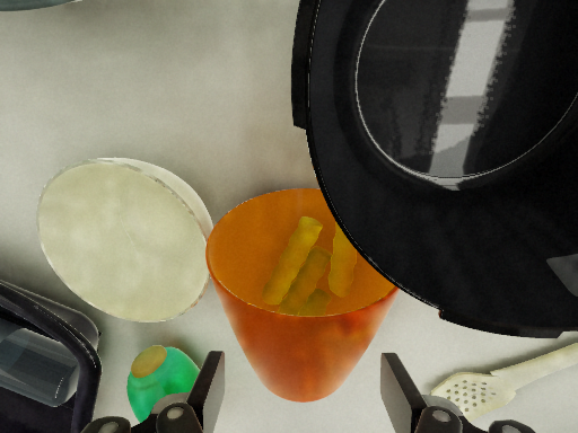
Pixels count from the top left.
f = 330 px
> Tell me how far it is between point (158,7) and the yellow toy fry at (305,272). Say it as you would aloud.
five inches
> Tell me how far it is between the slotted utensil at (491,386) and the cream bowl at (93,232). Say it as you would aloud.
nine inches
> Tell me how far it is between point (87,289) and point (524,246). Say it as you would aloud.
eight inches
